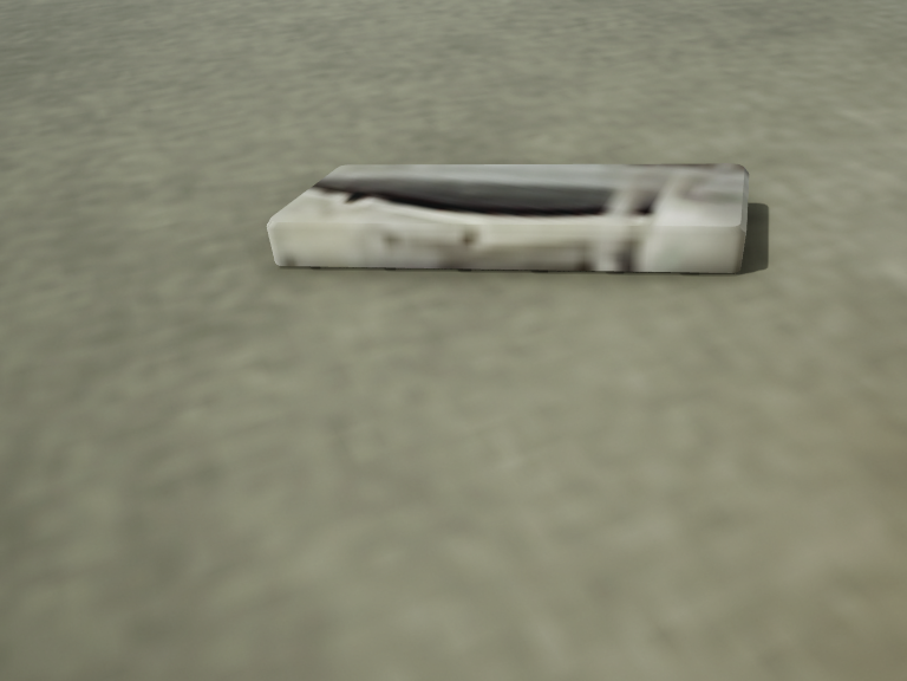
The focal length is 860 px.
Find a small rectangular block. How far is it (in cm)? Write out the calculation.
Location: (524, 199)
Endpoints: (270, 218), (747, 218)
Size in the image = 747 − 270 = 477 px
Actual size ≈ 9.2 cm
Depth = focal length × actual size / size in the image = 860 × 9.2 / 477 = 16.6 cm
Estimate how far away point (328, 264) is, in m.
0.174
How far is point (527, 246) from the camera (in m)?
0.166
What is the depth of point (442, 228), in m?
0.166
